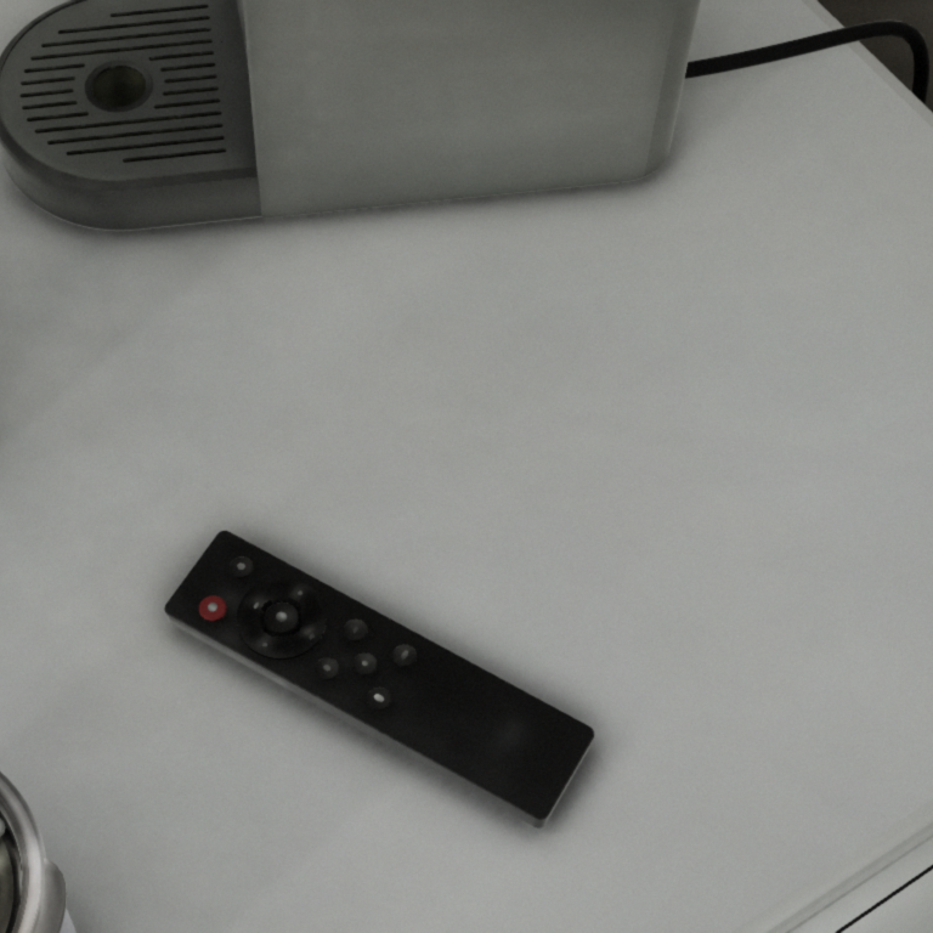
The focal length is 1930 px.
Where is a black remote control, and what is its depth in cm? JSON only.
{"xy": [307, 629], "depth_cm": 67.1}
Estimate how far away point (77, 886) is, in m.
0.641
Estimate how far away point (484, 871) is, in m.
0.643
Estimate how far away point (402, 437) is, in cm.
73.0
